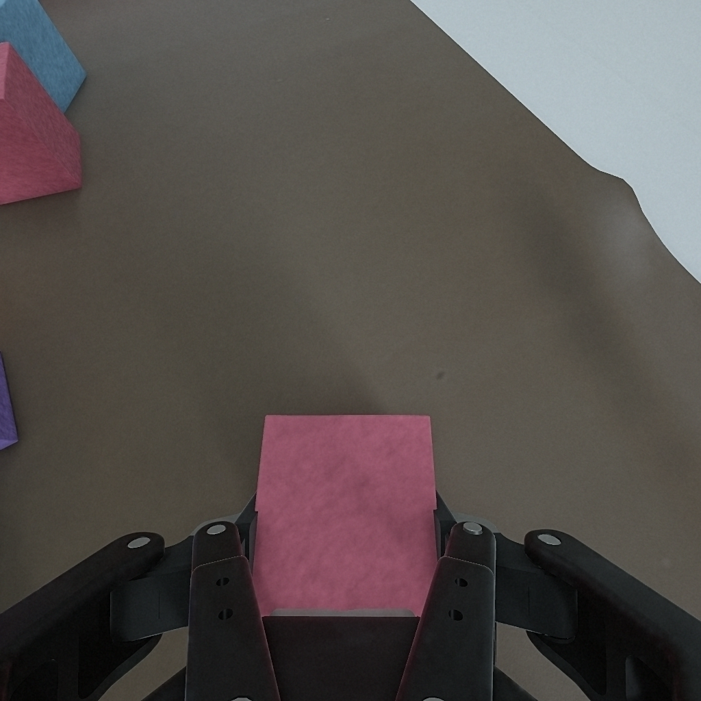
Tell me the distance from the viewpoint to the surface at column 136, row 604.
approximately 8 cm
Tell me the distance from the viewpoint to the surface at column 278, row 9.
approximately 33 cm
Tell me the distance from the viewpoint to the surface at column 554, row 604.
approximately 8 cm
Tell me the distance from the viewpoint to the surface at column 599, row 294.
approximately 21 cm
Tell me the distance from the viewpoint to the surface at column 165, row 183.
approximately 24 cm
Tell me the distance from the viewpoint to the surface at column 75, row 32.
approximately 32 cm
